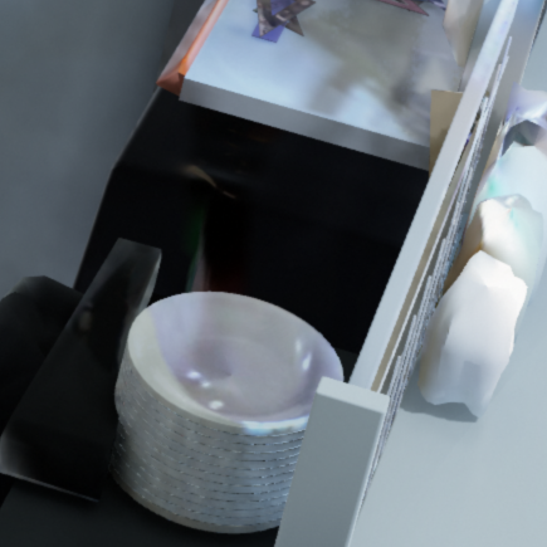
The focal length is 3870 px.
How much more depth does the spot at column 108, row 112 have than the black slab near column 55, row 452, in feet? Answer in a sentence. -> With the black slab near column 55, row 452 set to zero depth, the spot at column 108, row 112 sits at 4.9 ft.
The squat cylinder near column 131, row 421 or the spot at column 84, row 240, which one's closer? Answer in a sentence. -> Of the spot at column 84, row 240 and the squat cylinder near column 131, row 421, the shallower in depth is the squat cylinder near column 131, row 421.
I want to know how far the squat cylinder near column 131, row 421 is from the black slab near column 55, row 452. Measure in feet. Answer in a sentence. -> The distance from the squat cylinder near column 131, row 421 to the black slab near column 55, row 452 is 0.3 ft.
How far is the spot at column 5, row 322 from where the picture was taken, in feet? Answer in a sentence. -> The distance between the lens and the spot at column 5, row 322 is 13.2 ft.
